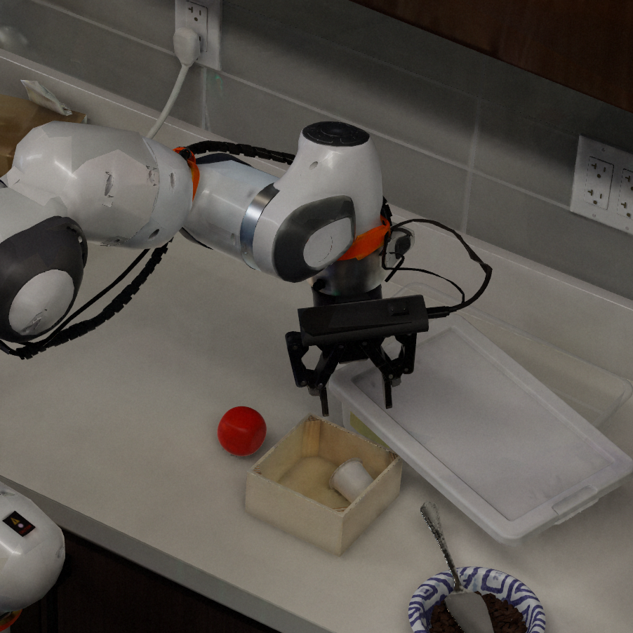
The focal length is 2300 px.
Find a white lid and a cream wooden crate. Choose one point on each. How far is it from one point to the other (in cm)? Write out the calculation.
White lid: at (440, 410), depth ≈ 267.4 cm
Cream wooden crate: at (283, 485), depth ≈ 271.9 cm
Gap across the image ≈ 20.5 cm
Depth gap = 271.9 − 267.4 = 4.5 cm
Straight-line distance = √(gap across the image² + depth gap²) = √(20.5² + 4.5²) = 21.0 cm
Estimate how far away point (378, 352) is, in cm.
249.9
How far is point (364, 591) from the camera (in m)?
2.602
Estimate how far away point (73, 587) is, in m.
2.768
